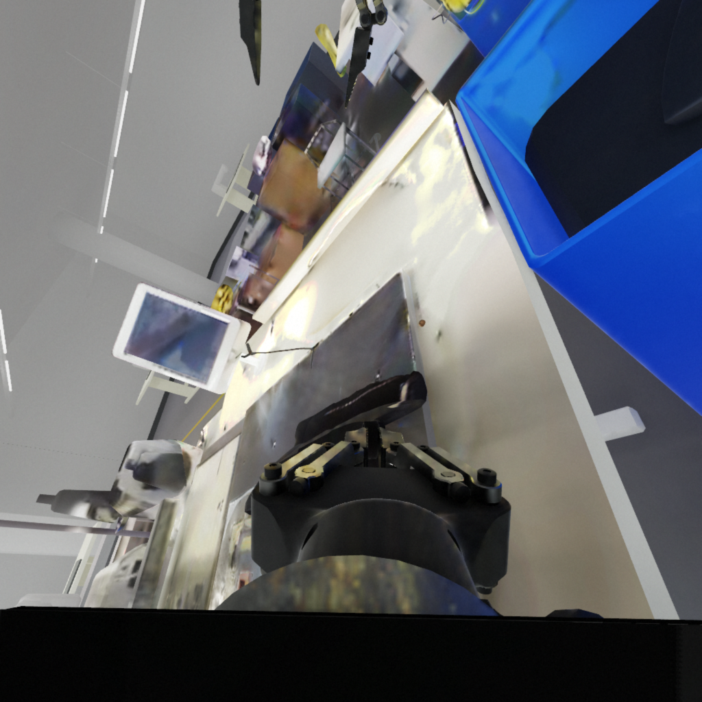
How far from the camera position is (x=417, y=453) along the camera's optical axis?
14.5 centimetres

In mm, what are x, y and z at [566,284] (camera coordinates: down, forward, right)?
(-65, 328, 210)

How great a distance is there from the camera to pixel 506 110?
0.556 meters

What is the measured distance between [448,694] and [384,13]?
39.8cm

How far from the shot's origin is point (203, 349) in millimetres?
653

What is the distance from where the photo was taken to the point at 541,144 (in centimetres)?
51.0

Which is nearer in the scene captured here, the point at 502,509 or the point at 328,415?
the point at 502,509

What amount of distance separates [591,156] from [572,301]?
0.228m

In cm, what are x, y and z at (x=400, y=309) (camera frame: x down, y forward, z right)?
(-4.8, 38.9, 5.8)

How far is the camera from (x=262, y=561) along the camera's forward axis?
0.381 ft

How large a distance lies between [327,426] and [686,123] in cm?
50.3

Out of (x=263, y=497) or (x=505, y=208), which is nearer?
(x=263, y=497)

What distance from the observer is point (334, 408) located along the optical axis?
15.60 inches

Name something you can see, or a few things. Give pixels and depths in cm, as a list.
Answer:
- white control panel (205, 349): 65.3 cm

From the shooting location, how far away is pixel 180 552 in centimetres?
71.7

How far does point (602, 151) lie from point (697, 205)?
215 millimetres

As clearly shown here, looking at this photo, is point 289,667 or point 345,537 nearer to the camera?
point 289,667

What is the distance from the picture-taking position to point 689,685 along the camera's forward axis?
0.014 meters
